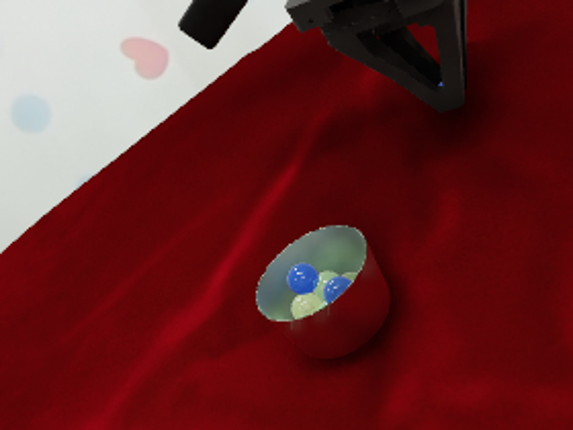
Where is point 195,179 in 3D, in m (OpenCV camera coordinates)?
(-0.059, -0.024, 0.546)

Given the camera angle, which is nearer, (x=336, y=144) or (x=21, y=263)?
(x=336, y=144)

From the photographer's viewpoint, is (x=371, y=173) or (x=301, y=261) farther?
(x=371, y=173)

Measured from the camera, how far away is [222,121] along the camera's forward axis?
594 mm

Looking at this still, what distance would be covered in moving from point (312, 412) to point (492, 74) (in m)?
0.217

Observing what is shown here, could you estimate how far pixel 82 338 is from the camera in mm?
469

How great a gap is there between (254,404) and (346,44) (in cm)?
17.3

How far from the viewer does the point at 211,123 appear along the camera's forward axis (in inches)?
23.65

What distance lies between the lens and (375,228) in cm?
39.8

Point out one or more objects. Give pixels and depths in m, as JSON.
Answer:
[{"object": "small tin", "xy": [348, 326], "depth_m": 0.330}]

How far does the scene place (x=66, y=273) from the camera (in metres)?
0.543

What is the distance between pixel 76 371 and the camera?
448 mm

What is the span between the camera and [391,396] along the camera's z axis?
1.028ft

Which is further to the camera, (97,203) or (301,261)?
(97,203)

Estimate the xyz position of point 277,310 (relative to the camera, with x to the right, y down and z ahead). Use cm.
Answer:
(-0.4, 4.0, 36.0)

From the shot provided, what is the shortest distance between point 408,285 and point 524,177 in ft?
0.238

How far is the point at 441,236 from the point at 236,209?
154mm

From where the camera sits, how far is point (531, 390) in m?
0.282
